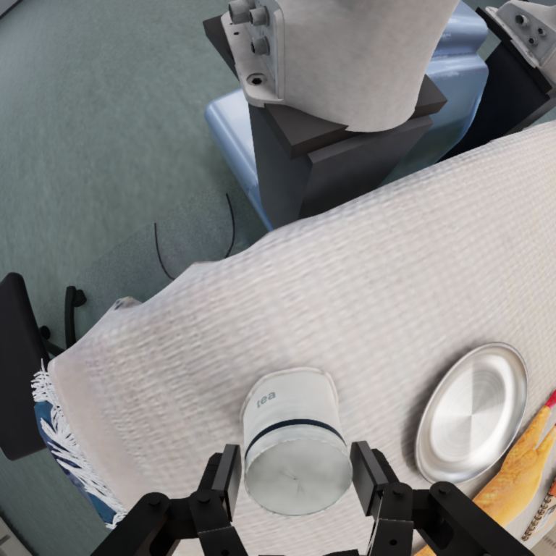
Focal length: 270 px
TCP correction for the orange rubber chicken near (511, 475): Right by 22.0 centimetres and down by 10.1 centimetres.
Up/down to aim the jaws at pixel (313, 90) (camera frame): Up.
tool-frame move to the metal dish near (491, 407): Right by 19.0 centimetres, down by 2.9 centimetres and forward by 6.2 centimetres.
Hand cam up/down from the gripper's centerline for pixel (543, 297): Up.
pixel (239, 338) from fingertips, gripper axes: Left by 3.6 centimetres, up by 5.0 centimetres and forward by 7.0 centimetres.
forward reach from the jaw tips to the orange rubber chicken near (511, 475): 2.6 centimetres.
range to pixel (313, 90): 15.8 centimetres.
